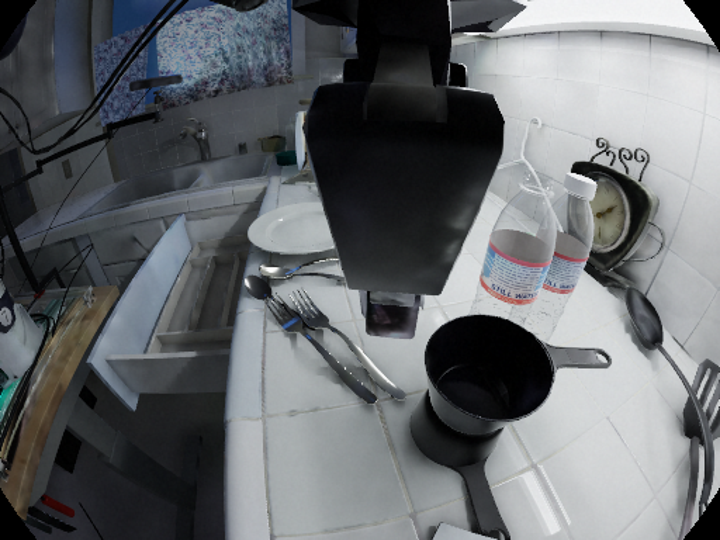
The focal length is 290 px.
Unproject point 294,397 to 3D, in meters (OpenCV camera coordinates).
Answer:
(-0.061, 0.119, 0.249)

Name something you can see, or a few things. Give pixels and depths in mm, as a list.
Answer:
- metal fork (384, 384): 259 mm
- black container (443, 442): 180 mm
- black spoon (650, 322): 274 mm
- water bottle (529, 260): 187 mm
- white plate (287, 225): 536 mm

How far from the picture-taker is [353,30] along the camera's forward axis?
2.674 feet

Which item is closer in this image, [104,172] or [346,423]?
[346,423]

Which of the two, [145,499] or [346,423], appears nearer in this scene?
[346,423]

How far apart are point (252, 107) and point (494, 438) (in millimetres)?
1537

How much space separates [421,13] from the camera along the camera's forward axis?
0.042 m

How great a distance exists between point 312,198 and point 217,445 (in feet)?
3.579

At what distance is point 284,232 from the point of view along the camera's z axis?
51.2 centimetres

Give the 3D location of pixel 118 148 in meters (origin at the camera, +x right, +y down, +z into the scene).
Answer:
(-1.324, -0.668, 1.103)

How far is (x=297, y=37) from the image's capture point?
1.054 metres

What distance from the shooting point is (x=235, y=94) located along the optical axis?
1.160 metres

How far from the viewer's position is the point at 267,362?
284 millimetres

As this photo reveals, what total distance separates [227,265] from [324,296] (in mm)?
522

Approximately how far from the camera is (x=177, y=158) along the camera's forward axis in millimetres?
1248

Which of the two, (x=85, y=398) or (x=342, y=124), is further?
(x=85, y=398)

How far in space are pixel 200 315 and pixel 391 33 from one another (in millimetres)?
687

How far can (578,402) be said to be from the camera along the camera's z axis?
219mm
